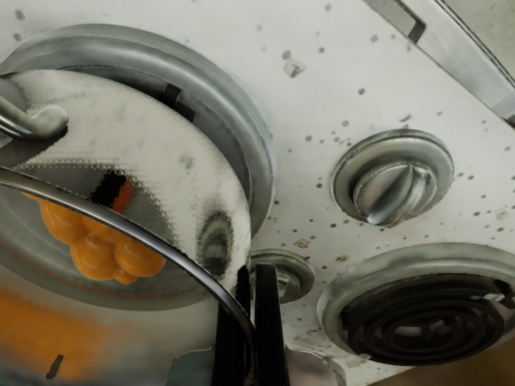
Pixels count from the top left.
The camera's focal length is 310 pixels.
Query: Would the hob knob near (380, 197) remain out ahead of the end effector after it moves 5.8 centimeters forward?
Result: no
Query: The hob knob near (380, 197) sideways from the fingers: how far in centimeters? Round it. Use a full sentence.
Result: Compared with the fingertips, the hob knob near (380, 197) sits off to the side by 6 centimeters to the right.
